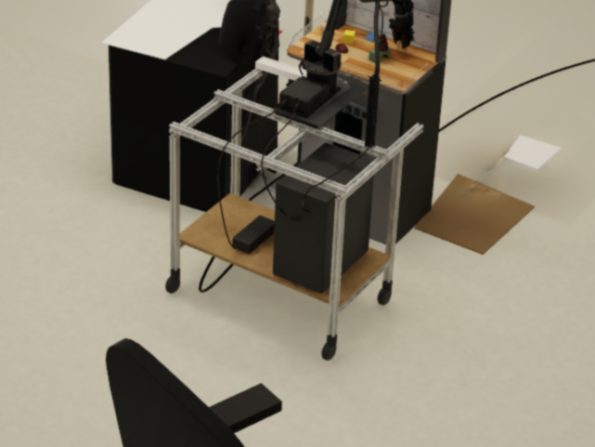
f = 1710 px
Find the distance between point 281,248 and the camera. Measure in cm. Answer: 458
How far is the bag at pixel 242,18 from where the picture was taken? Measure in cm. Answer: 494
Is point 357,29 in excess of 1000 centimeters from the lens? Yes or no? Answer: no
What depth does the camera see point 229,59 at? Measure in cm. Answer: 499
